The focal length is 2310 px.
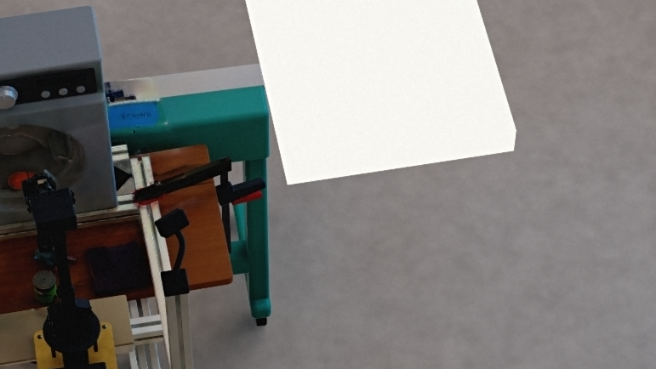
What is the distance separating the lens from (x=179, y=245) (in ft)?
12.976

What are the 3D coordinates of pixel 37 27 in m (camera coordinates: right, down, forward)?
(-0.527, -0.284, 4.172)

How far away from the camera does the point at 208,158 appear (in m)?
4.590

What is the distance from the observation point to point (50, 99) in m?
4.187

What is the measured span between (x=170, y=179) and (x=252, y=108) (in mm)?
247

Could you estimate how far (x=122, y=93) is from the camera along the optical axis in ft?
15.168

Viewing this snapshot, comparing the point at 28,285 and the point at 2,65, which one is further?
the point at 28,285

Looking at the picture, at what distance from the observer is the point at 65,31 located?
416.6 cm

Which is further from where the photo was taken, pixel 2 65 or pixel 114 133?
pixel 114 133

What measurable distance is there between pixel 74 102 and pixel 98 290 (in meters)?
0.401

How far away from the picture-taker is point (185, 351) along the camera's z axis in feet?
13.449

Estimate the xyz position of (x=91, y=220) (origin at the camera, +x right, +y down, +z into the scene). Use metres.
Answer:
(-0.460, 0.070, 4.484)

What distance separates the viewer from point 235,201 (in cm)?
462.3

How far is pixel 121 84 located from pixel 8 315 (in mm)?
606

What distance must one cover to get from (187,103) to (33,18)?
51.7 cm

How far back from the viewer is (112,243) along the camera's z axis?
4466 millimetres

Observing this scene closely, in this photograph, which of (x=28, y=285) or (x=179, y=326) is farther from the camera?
(x=28, y=285)
